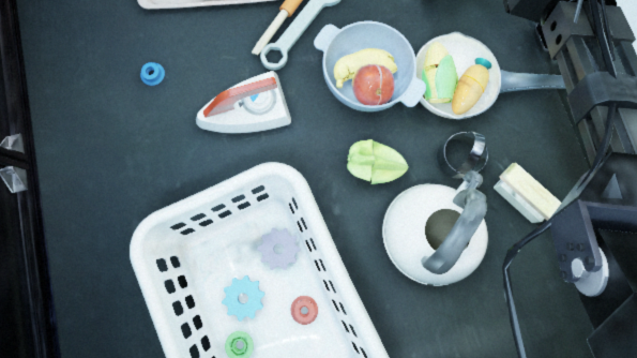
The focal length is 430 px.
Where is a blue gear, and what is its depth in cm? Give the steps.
Pixel: (234, 293)
Edge pixels: (239, 321), (247, 275)
Span in pixels = sqrt((247 - 239)**2 + (321 - 275)**2) = 47 px
Physical span ~ 5.4 cm
Depth = focal length * physical span / span in pixels = 430 * 5.4 / 47 = 49.4 cm
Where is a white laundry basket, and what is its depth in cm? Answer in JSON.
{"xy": [316, 346], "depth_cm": 52.9}
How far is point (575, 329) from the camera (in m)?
0.531
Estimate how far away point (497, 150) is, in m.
0.583
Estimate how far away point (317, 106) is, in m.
0.602
